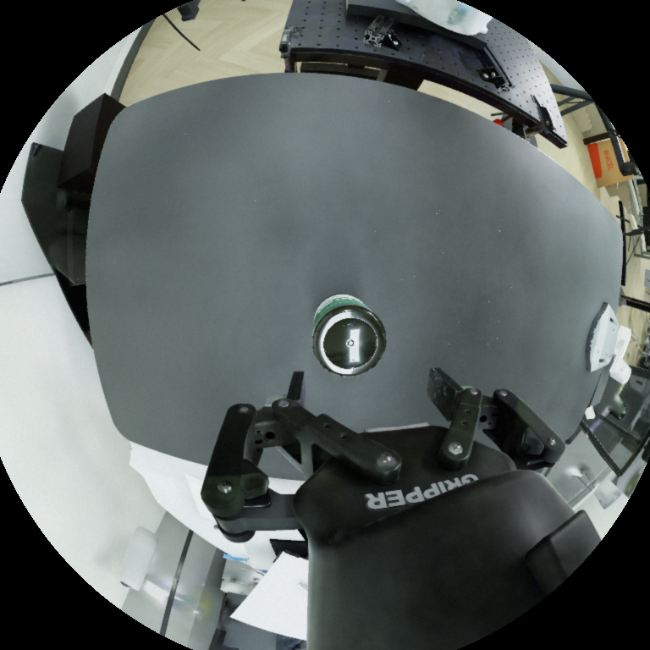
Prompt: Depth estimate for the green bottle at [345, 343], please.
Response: around 20.1 centimeters

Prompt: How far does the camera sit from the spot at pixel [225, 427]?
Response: around 8.7 centimeters

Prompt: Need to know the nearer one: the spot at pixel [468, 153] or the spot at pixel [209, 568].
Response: the spot at pixel [468, 153]

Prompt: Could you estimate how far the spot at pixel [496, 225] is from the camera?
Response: around 28.2 centimeters

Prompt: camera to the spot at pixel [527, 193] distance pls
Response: around 26.6 centimeters

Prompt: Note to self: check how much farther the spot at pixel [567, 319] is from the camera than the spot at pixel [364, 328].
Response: around 12.8 centimeters

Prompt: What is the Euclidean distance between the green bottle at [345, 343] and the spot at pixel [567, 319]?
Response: around 50.8 centimeters

